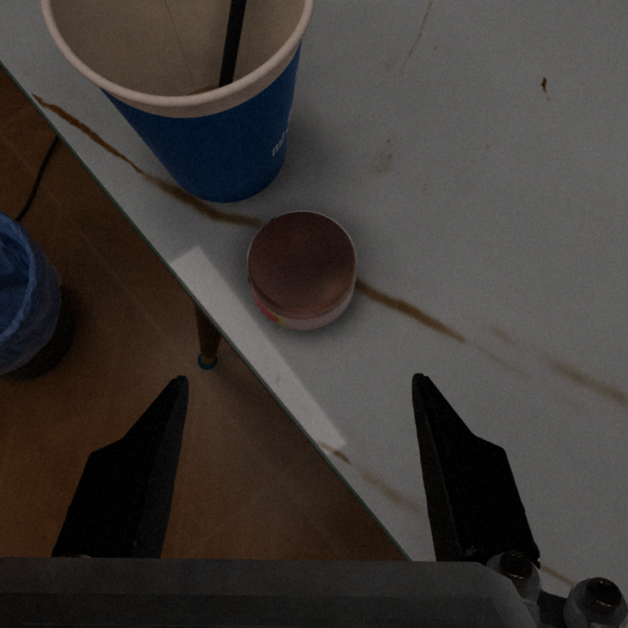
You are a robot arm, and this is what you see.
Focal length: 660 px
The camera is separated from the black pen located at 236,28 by 25.8 centimetres.
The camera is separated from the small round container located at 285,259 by 26.7 centimetres.
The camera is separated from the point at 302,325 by 27.6 centimetres.
